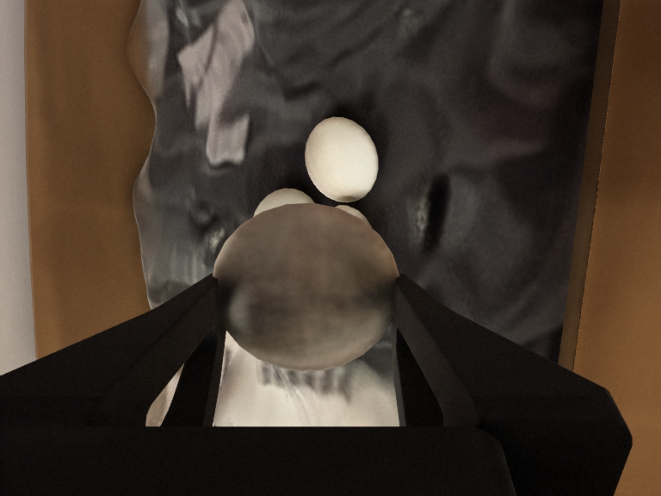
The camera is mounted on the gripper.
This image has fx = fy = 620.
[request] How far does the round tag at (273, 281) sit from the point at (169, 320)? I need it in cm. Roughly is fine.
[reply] 3
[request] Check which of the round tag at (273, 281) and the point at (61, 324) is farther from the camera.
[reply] point at (61, 324)
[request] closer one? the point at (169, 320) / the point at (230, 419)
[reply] point at (169, 320)
